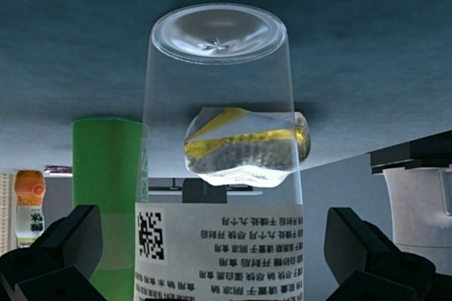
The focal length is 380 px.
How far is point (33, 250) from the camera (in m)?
0.105
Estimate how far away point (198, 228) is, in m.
0.124
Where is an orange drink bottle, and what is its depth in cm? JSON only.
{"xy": [34, 185], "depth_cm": 87.9}
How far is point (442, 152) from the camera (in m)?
0.651
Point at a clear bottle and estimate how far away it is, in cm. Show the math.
Pixel: (234, 118)
Edges: (139, 156), (298, 159)
Size in the image = sqrt((298 - 139)^2 + (159 - 156)^2) = 159 px
Actual size ≈ 5.6 cm
Depth = focal length * actual size / size in the image = 380 * 5.6 / 159 = 13.4 cm
